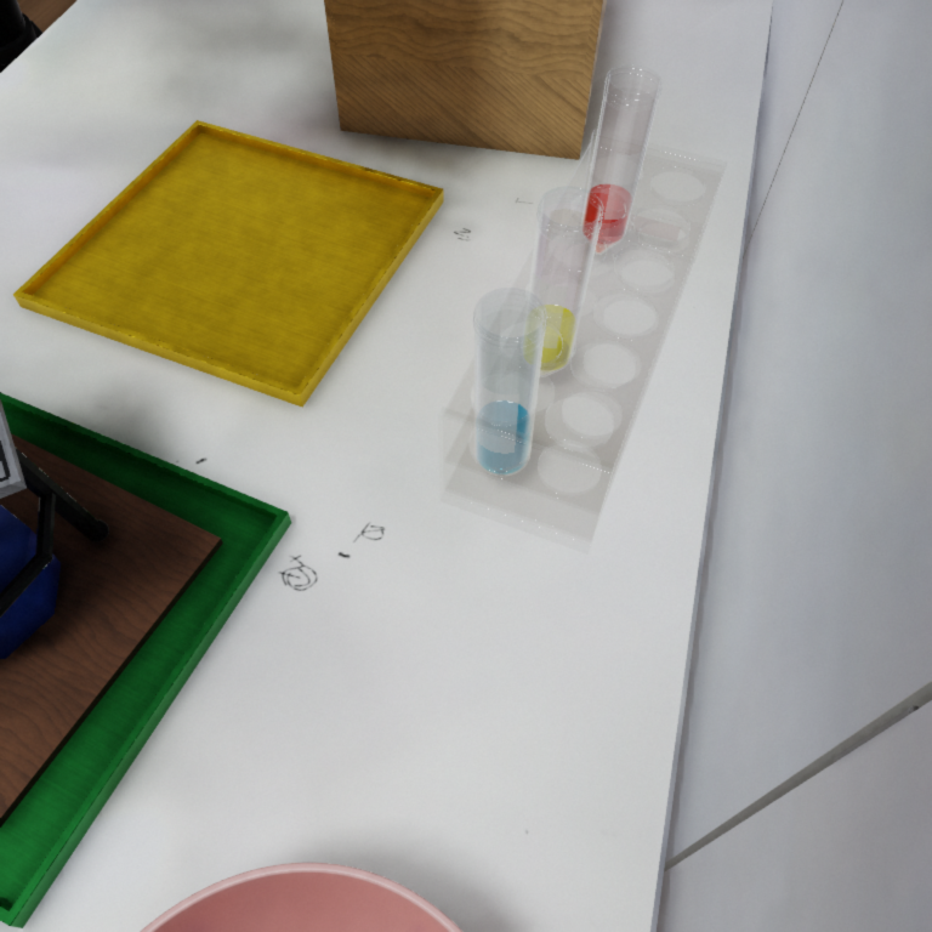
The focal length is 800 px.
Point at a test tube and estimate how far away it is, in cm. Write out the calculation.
Pixel: (499, 371)
Opposite edges: (510, 287), (510, 421)
Span in the image = 421 - 287 = 134 px
Physical span ≈ 6.0 cm
Distance from the camera = focal length * physical span / span in the image = 800 * 6.0 / 134 = 35.8 cm
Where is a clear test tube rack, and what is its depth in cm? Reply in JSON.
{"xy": [577, 460], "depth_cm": 34.4}
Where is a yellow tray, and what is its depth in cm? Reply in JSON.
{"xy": [265, 314], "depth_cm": 48.6}
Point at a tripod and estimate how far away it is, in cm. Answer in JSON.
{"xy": [46, 489], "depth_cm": 34.6}
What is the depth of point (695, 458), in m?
0.436
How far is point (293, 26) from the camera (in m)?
0.685
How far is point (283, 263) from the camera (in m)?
0.512
